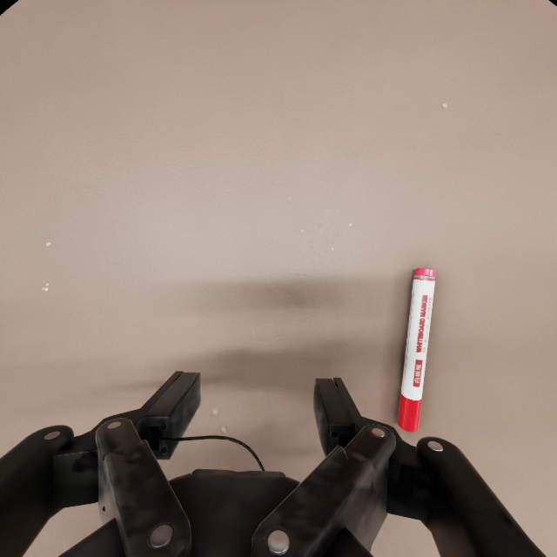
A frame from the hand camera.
Give the depth of pixel x=131, y=461 relative to the camera. Give it in meters. Leave out the unit.
0.081
Report the point-to-point distance between the whiteboard marker at x=415, y=384 and pixel x=445, y=41. Give it in meters. Leave out the unit.
0.294
The whiteboard marker at x=415, y=384 — depth in meters? Leave out the unit.
0.227
